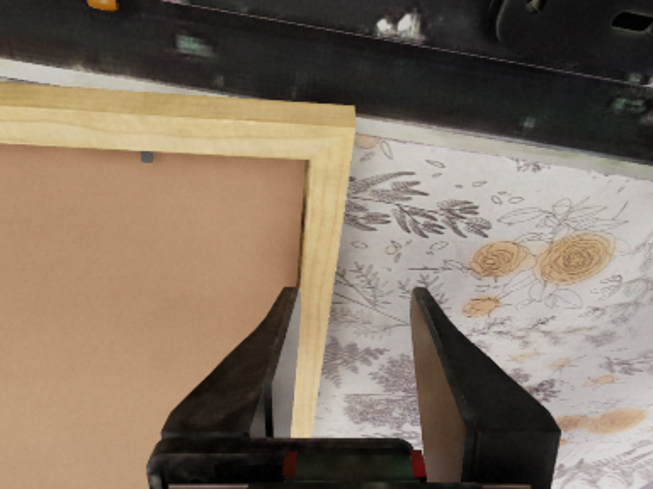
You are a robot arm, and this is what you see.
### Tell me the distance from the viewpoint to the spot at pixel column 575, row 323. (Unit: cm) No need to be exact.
about 30 centimeters

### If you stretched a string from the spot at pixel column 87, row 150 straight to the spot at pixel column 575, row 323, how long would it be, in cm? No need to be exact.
about 28 centimeters

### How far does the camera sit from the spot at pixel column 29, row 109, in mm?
about 174 millimeters

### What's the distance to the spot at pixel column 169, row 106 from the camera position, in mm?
about 181 millimeters

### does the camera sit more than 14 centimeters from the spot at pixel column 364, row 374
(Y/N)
Y

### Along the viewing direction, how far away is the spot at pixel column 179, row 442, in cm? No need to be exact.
about 12 centimeters

